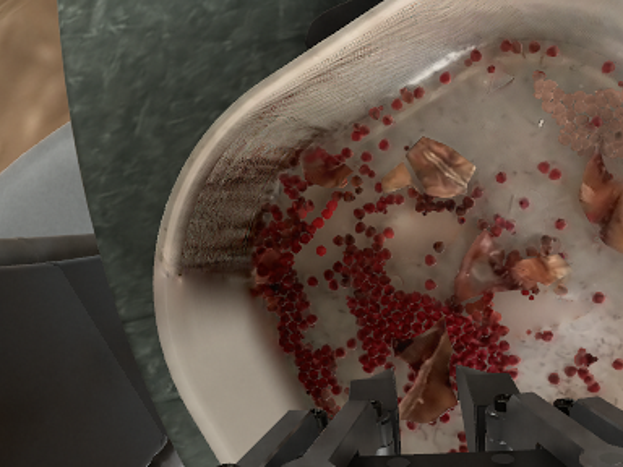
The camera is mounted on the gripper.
I want the one farther from the camera, the pod chaff located at (432, 365) or point (145, 234).
Answer: Point (145, 234).
What's the camera depth reading for the dried plant fragment located at (331, 177)?
Answer: ~28.8 centimetres.
What's the distance to point (51, 269) from the camera position?
Answer: ~49.0 centimetres.
